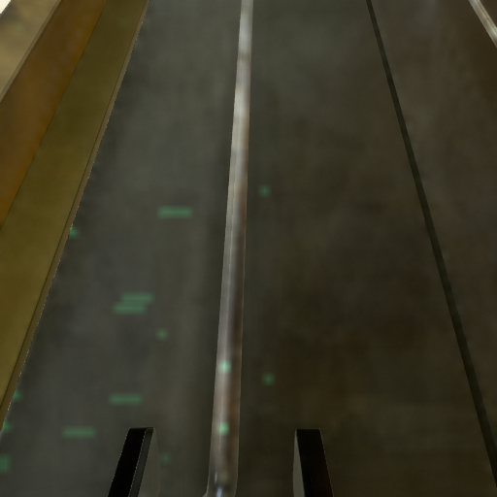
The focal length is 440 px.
To get my fingers lined up with the point at (363, 67), which way and how far do I move sideways in mm? Answer: right by 94
In the eye-in-hand camera, how far vertically is the point at (363, 67) from the gripper's approach line in mm? Answer: up by 90
Along the gripper's pointing direction, how far is the fingertip plane from the point at (363, 67) in mm? Leave out the unit. Answer: 274
